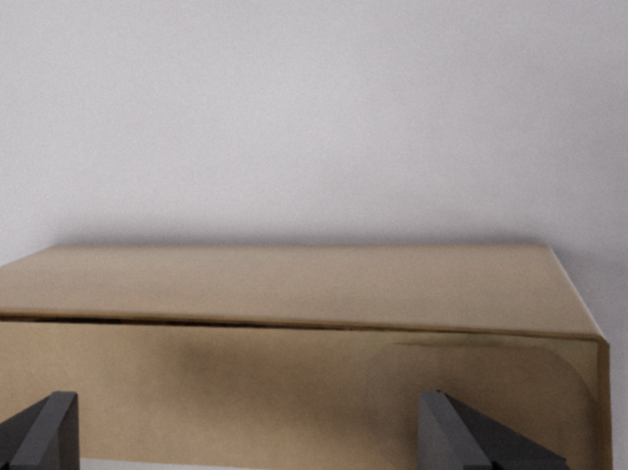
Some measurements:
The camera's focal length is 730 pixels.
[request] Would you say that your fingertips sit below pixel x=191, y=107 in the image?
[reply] Yes
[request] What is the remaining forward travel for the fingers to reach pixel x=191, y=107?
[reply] 5.0 inches
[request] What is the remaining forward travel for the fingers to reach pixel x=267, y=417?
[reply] 0.5 inches
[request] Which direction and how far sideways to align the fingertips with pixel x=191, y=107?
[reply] Left: 0.9 inches
